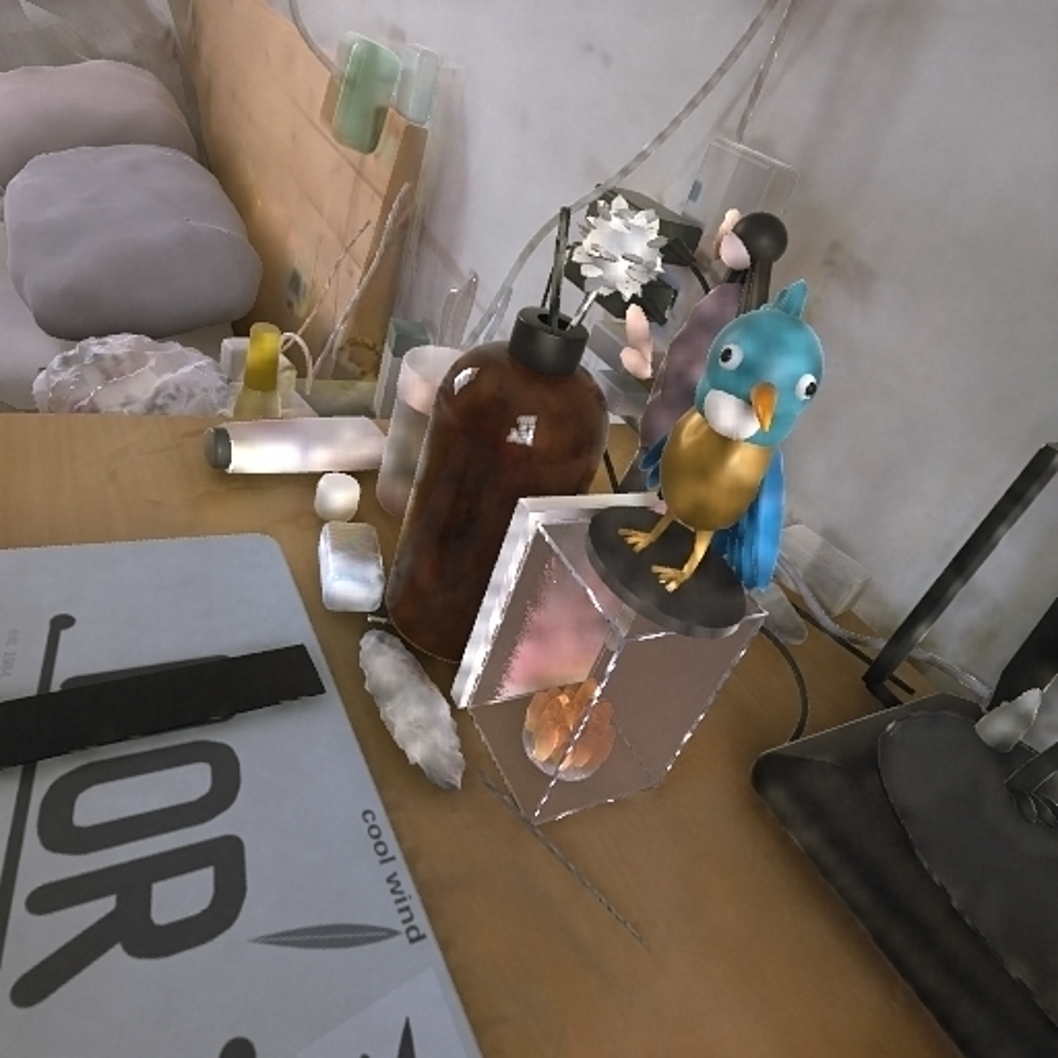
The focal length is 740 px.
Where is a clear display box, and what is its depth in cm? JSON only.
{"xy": [552, 631], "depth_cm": 26.1}
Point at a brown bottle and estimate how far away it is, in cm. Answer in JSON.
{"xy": [472, 459], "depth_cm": 28.3}
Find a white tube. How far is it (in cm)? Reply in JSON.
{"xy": [304, 449], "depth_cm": 41.1}
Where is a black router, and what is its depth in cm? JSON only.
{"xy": [961, 982], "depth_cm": 26.1}
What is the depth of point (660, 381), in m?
0.405
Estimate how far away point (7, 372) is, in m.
0.892
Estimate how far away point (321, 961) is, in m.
0.223
